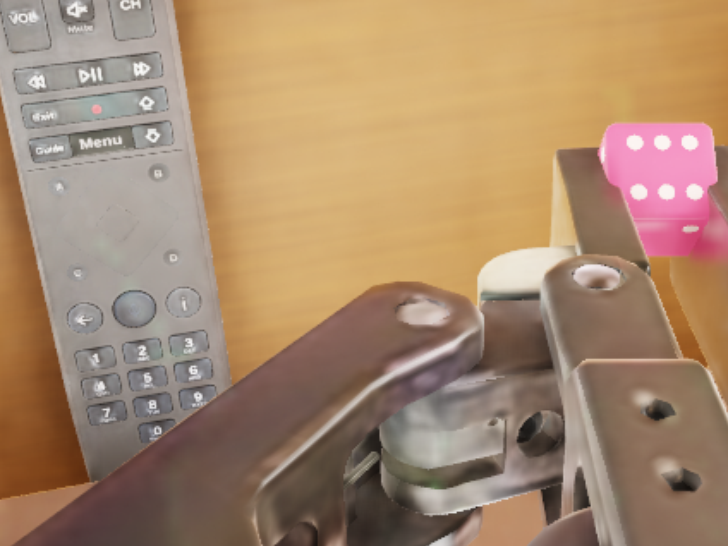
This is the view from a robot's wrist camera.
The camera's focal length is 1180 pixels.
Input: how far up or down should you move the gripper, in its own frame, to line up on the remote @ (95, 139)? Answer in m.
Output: It's 0.041 metres down in the gripper's frame.
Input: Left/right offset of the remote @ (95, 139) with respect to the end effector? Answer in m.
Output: 0.112 metres to the left, roughly.
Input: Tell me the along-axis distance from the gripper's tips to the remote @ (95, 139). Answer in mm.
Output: 131 millimetres ahead.
